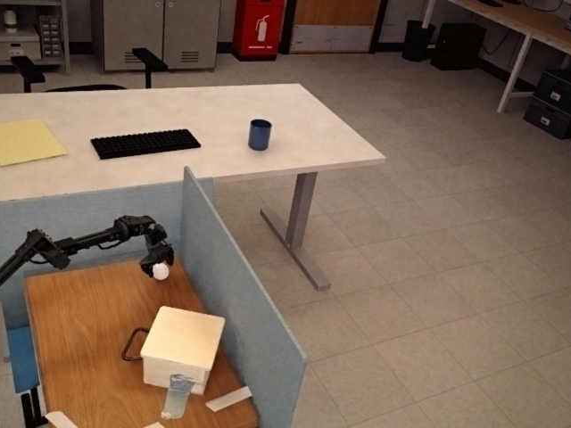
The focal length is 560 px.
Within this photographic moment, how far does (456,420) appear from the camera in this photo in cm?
209.4

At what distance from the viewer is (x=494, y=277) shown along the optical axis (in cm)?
287.8

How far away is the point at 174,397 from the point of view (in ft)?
3.944

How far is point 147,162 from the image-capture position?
6.198ft

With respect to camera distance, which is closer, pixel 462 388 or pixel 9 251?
pixel 9 251

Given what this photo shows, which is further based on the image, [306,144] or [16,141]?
[306,144]

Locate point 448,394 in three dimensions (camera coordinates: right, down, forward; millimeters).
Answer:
(637, 707, 2191)

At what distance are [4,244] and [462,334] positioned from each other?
1894 mm

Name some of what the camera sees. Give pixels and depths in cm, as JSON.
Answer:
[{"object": "cream drawer box", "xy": [171, 351], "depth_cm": 117.6}, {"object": "black keyboard", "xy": [132, 143], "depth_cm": 194.5}, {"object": "desk mug", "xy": [255, 135], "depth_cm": 204.2}]

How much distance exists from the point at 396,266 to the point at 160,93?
1418 millimetres

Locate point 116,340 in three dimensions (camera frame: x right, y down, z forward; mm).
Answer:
(-396, 295, 1307)

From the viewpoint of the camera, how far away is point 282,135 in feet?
7.299

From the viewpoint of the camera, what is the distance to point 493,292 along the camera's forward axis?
109.13 inches

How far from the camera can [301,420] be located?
1.989m

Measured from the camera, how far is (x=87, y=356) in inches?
49.48

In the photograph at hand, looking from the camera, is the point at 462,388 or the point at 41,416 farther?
the point at 462,388

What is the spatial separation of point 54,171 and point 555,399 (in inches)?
81.73

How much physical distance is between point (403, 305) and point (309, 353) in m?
0.579
